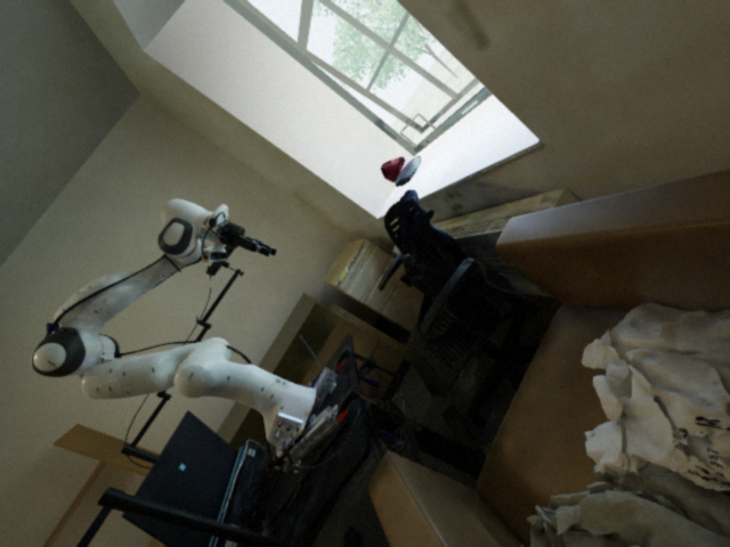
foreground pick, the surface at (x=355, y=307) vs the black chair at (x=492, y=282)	The black chair at (x=492, y=282).
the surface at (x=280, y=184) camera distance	2.4 metres.
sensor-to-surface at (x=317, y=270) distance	2.6 metres.
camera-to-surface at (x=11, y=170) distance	1.7 metres.
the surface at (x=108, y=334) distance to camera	2.2 metres.
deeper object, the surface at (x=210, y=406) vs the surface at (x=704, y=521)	The surface at (x=210, y=406).
